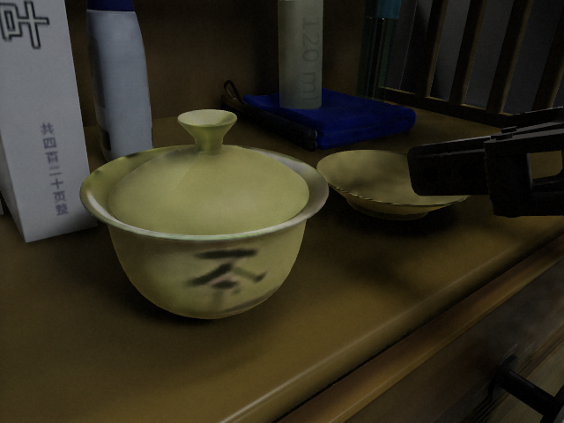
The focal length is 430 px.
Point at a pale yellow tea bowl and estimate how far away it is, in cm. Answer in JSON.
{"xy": [248, 267], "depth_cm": 14.0}
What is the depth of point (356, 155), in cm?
30.8
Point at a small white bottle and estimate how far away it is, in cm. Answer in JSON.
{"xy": [118, 89], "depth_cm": 28.5}
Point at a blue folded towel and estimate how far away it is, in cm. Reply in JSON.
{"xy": [373, 121], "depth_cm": 39.7}
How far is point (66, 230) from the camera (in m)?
0.221
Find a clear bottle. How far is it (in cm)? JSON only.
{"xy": [379, 63], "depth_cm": 49.0}
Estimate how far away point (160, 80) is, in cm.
43.1
